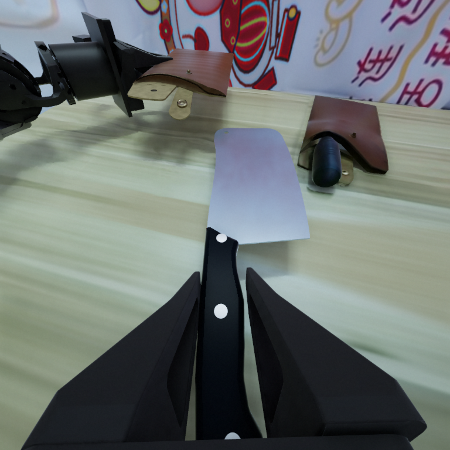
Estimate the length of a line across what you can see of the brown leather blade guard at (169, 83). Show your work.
True span ≈ 12.4 cm
Edges: (135, 80), (227, 88)
Span in pixels = sqrt((227 - 135)^2 + (88 - 80)^2) = 92 px
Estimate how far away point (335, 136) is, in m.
0.26
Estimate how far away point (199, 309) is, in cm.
10.4
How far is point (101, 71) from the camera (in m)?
0.24
